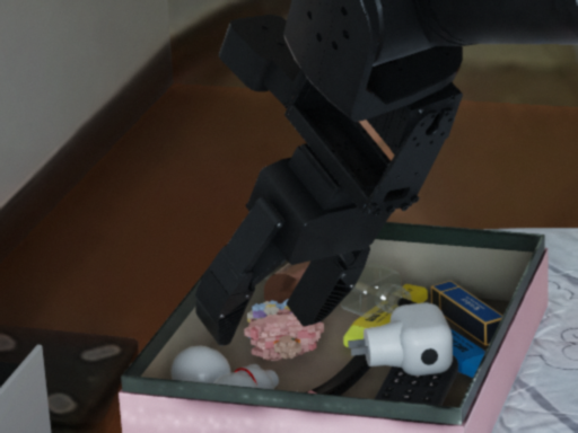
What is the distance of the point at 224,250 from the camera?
144.8cm

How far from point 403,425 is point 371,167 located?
0.17m

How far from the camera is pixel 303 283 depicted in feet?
5.05

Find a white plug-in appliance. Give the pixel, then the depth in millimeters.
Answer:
(428, 343), 1523 millimeters

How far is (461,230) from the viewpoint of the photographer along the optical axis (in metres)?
1.67

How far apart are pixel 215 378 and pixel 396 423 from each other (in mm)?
169

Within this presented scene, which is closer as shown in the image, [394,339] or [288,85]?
[288,85]

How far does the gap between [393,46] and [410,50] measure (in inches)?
0.78

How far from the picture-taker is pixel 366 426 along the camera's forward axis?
1.43 m

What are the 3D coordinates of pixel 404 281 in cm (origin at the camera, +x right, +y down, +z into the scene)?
(9.0, 5.1, 170.4)

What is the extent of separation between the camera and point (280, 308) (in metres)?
1.63

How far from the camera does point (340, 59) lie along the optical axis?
1.28 metres

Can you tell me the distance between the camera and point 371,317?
5.380 feet

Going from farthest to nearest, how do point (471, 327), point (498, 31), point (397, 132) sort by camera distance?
point (471, 327) → point (397, 132) → point (498, 31)

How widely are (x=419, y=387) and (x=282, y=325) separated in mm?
125

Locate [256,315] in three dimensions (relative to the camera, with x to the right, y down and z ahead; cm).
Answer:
(-2.4, 7.3, 162.0)

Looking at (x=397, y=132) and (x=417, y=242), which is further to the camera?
(x=417, y=242)

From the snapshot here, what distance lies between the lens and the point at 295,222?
1.41m
